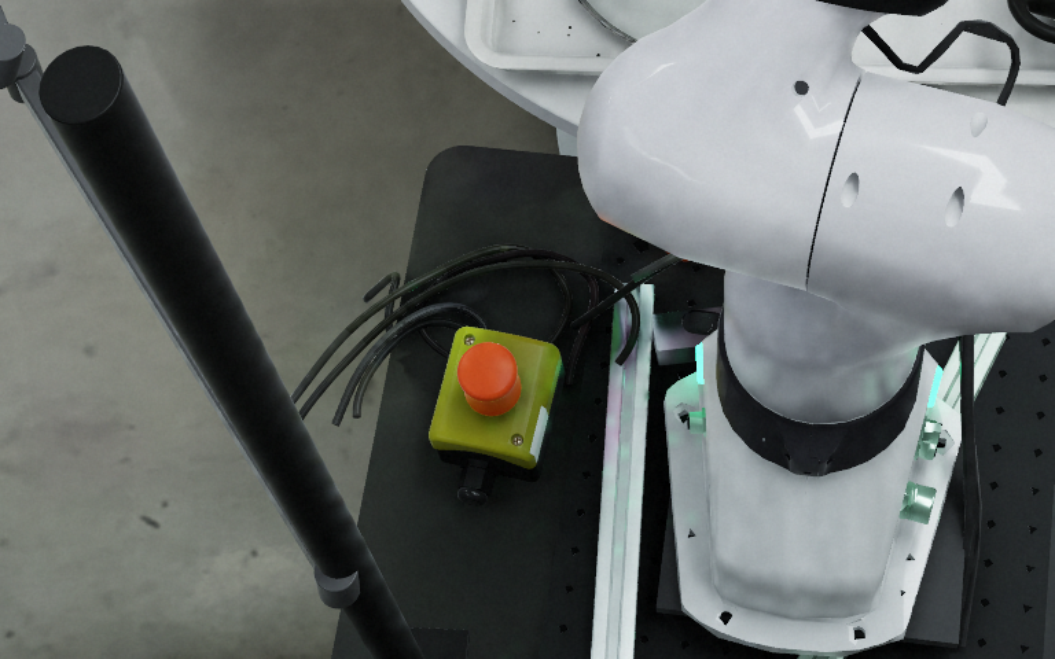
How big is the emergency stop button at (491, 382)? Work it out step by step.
Physical span ≈ 4.8 cm
Opposite edges: (475, 345), (505, 411)
Span in the image = √((505 − 475)² + (411 − 345)²) = 72 px
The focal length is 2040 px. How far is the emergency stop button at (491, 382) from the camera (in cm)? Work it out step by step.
Depth = focal length × physical span / span in the image = 2040 × 4.8 / 72 = 136.0 cm
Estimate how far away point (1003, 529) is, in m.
1.287
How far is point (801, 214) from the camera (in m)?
0.939
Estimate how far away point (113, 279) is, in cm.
239.4
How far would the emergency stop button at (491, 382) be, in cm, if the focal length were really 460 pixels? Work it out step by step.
Depth = focal length × physical span / span in the image = 460 × 4.8 / 72 = 30.7 cm
